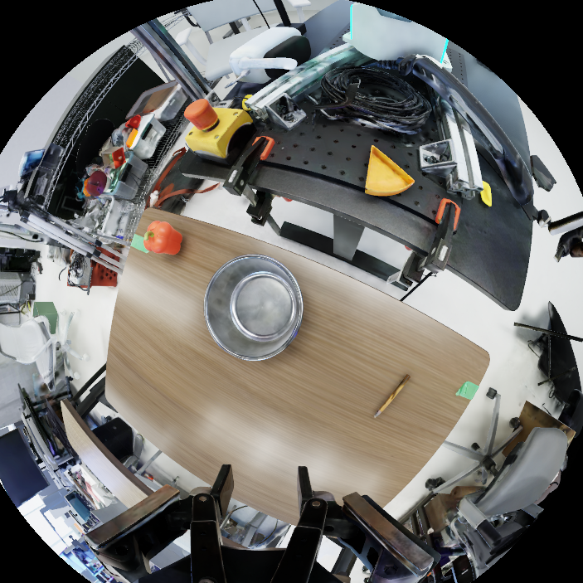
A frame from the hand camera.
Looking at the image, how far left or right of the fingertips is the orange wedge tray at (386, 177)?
14.2cm to the right
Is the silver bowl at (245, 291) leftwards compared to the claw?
yes
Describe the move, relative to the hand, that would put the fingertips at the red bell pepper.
15.6cm to the left / 22.3cm up / 11.6cm forward
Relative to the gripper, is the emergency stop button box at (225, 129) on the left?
yes
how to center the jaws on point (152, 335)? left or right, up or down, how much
21.1cm to the left / 9.6cm up
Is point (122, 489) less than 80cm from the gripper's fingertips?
yes
